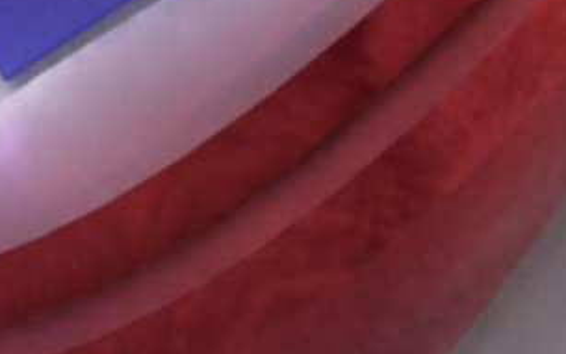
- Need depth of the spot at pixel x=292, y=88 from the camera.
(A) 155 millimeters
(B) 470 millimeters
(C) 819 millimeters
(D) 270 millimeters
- D
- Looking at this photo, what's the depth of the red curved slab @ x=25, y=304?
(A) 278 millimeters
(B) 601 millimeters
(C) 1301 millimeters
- A
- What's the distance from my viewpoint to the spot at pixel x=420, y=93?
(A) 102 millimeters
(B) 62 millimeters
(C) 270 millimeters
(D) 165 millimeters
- C
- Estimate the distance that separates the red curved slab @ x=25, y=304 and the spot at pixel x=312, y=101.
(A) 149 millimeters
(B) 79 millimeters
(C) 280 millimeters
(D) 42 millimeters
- B
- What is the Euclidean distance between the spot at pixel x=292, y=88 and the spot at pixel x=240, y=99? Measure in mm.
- 14 millimeters
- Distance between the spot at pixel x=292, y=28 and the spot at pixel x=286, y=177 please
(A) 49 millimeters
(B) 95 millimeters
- A
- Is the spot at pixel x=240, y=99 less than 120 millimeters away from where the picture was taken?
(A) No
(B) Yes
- A
